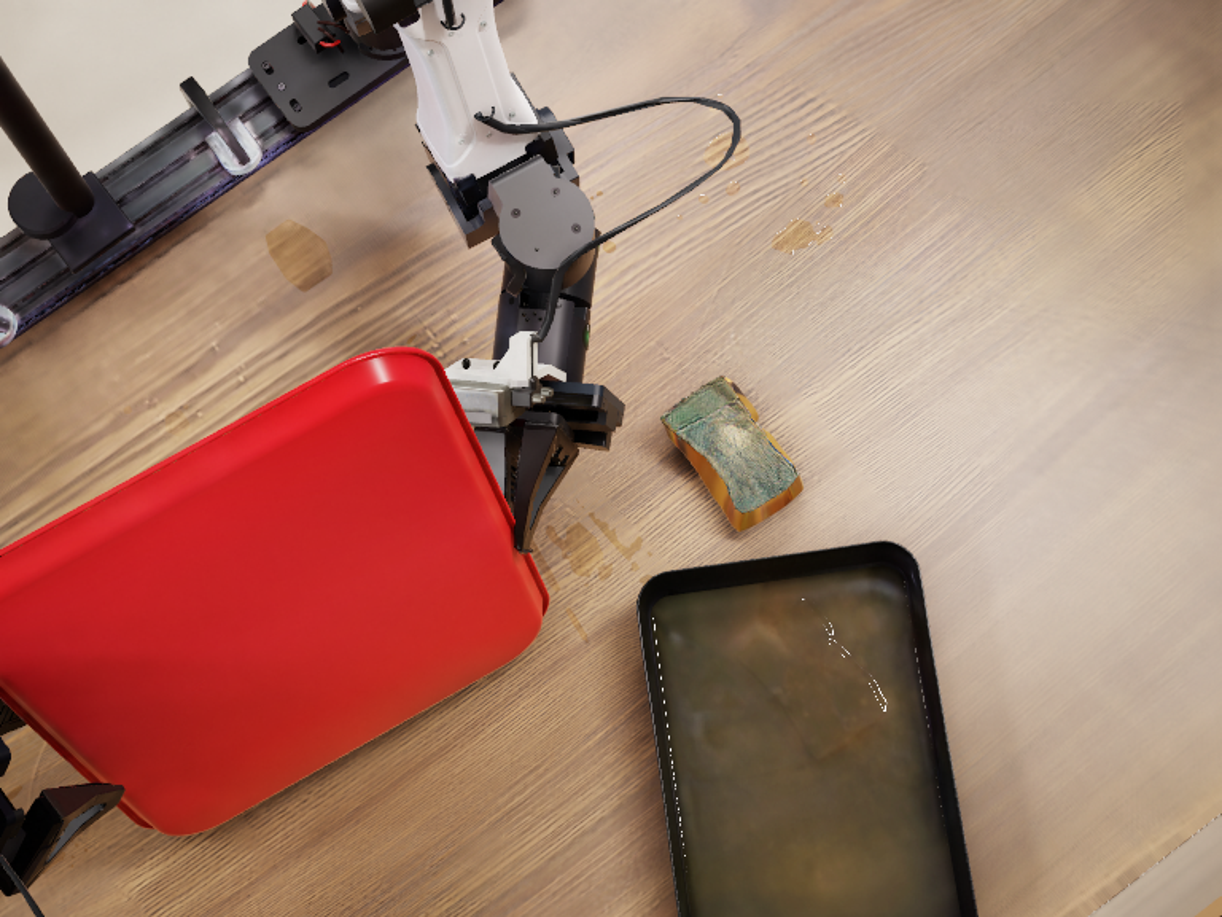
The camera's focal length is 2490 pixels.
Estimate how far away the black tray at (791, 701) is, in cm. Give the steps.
Real size ≈ 18.5 cm
Edges: (658, 766), (946, 725)
Size in the image = sqrt((946 - 658)^2 + (766 - 725)^2) = 291 px
Distance from the camera = focal length * real size / size in the image = 2490 * 18.5 / 291 = 158.3 cm
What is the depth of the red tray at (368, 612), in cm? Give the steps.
Real size ≈ 29.5 cm
Edges: (33, 729), (494, 476)
Size in the image = sqrt((494 - 33)^2 + (729 - 476)^2) = 526 px
Distance from the camera = focal length * real size / size in the image = 2490 * 29.5 / 526 = 139.6 cm
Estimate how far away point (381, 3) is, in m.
1.337
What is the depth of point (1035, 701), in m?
1.621
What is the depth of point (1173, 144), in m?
1.714
